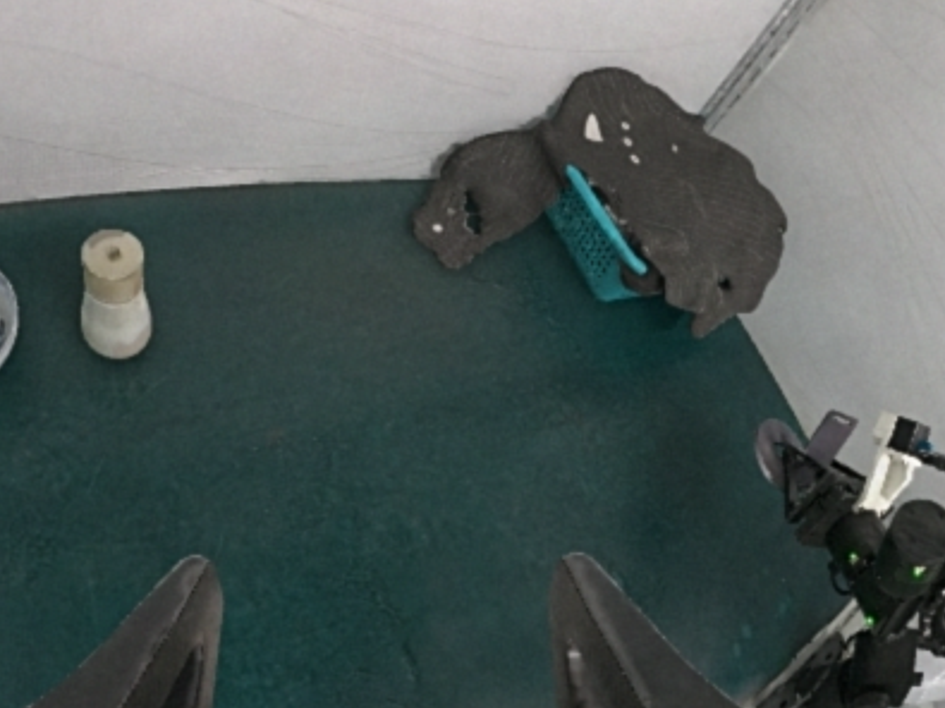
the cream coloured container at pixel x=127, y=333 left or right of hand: Left.
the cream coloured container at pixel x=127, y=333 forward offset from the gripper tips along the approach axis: 35.7 cm.
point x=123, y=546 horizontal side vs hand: Left.
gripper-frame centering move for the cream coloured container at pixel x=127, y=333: Left by 21.6 cm / down by 16.2 cm.
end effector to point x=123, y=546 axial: 22.9 cm.
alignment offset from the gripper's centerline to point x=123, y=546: Left by 20.4 cm / down by 27.6 cm.
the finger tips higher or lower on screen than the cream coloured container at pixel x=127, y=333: Lower.
